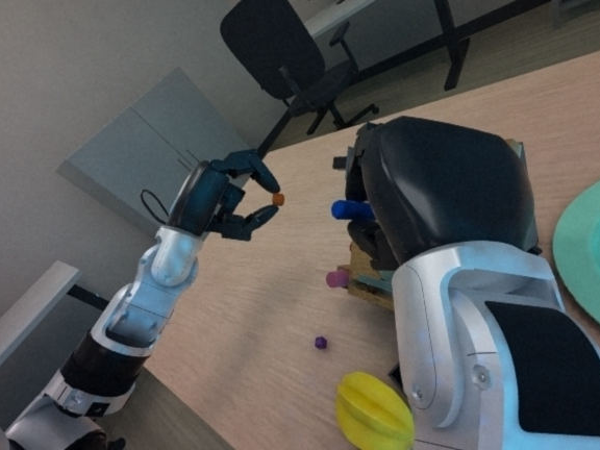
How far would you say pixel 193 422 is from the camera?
137.6 centimetres

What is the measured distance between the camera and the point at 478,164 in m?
0.14

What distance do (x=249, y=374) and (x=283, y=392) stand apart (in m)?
0.08

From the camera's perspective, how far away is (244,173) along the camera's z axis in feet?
1.14

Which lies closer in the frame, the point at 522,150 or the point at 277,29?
the point at 522,150

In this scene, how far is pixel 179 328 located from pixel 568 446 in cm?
71.8

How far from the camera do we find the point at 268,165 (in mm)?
1017

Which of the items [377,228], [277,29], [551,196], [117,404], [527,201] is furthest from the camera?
[277,29]

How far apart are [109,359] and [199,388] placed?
0.962ft

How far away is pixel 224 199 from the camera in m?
0.39

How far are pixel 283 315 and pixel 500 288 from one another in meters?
0.42

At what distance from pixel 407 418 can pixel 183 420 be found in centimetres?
152.8

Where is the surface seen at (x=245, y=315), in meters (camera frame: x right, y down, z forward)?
(-0.106, 0.176, 0.568)

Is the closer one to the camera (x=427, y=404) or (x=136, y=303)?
(x=427, y=404)

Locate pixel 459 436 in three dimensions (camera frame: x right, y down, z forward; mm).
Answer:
(47, 62, 81)

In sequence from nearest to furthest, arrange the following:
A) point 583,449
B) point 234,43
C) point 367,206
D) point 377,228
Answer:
point 583,449
point 377,228
point 367,206
point 234,43

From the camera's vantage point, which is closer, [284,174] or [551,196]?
[551,196]

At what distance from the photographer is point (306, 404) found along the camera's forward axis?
37.8 centimetres

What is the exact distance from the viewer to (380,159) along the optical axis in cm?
14.1

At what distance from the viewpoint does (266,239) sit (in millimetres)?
706

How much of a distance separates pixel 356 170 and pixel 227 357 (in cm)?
44.6

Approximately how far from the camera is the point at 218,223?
34.6 centimetres

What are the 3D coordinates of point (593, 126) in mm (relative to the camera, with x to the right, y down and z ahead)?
(413, -139, 383)
